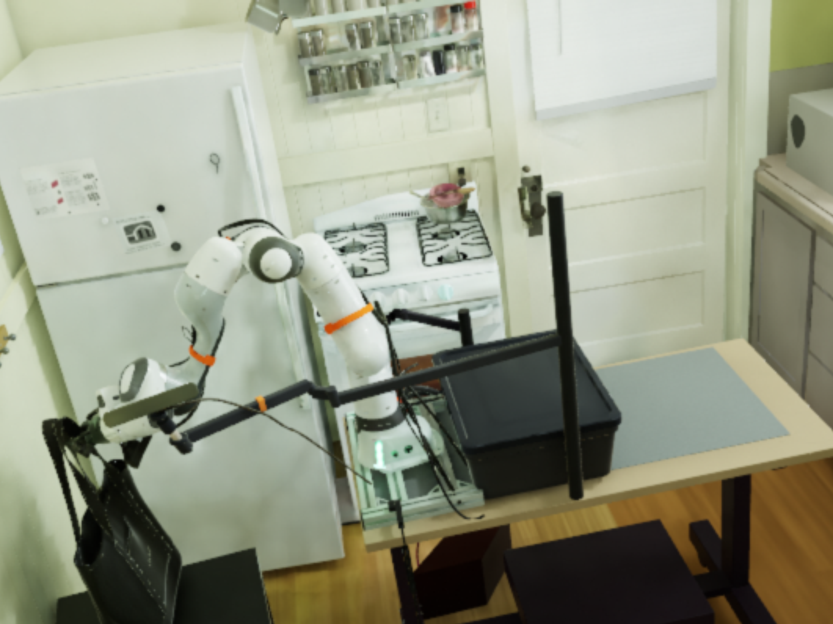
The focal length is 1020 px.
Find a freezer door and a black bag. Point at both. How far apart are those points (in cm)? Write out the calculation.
Freezer door: pixel (126, 182), depth ~ 280.7 cm
Black bag: pixel (121, 530), depth ~ 258.8 cm
Offset in the image plane ~ 92.4 cm
Depth offset = 280.7 - 258.8 = 21.9 cm
Straight-line distance = sqrt(offset in the image plane**2 + depth offset**2) = sqrt(92.4**2 + 21.9**2) = 95.0 cm
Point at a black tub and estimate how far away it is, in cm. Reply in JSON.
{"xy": [496, 482], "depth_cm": 245.2}
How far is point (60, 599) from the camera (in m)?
2.82
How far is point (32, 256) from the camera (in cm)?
286.7
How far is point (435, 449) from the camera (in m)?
2.62
